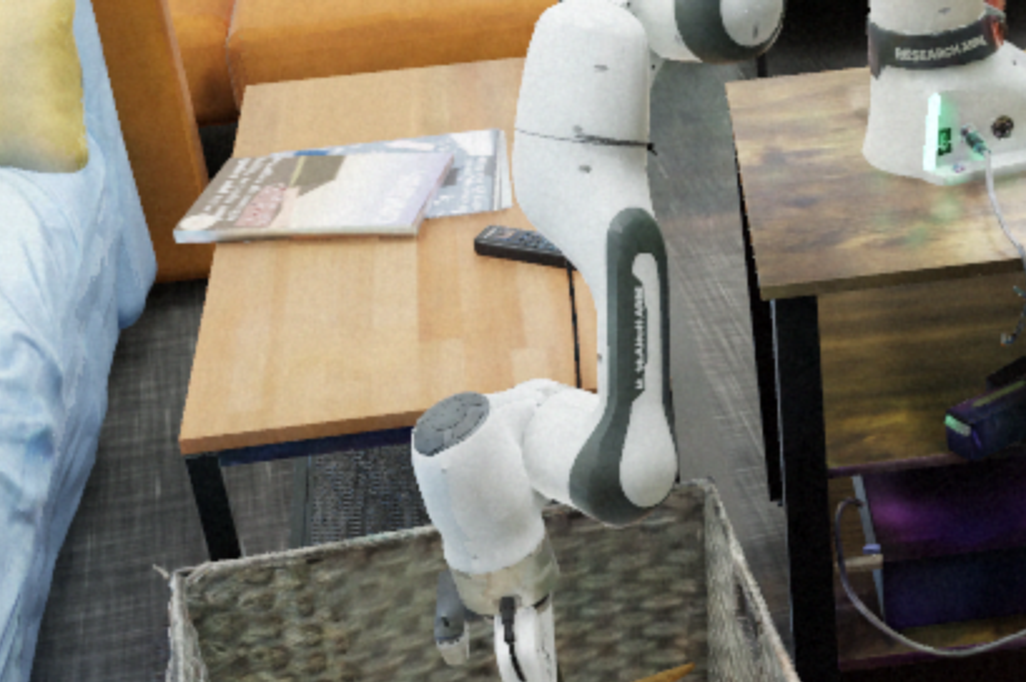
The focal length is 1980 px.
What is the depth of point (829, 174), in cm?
196.0
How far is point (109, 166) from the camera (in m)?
2.70
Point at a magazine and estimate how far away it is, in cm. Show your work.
Pixel: (364, 186)
Opposite edges: (198, 200), (436, 193)
Size in the image = √((436 − 198)² + (200 − 193)²) = 238 px
True size ≈ 26.9 cm
Distance from the camera = focal length × true size / size in the image = 1980 × 26.9 / 238 = 223.8 cm
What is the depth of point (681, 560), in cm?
192.9
